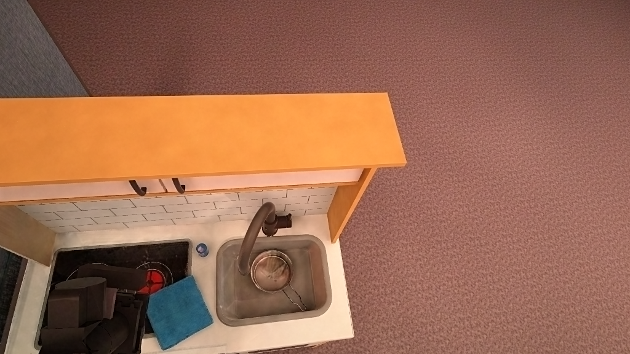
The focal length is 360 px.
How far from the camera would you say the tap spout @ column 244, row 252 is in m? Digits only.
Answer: 0.63
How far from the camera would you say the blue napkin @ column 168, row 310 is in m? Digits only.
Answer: 0.71
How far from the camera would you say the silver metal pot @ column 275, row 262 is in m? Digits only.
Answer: 0.86
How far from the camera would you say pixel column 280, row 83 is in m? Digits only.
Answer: 1.88
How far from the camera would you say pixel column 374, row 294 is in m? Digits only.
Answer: 1.42
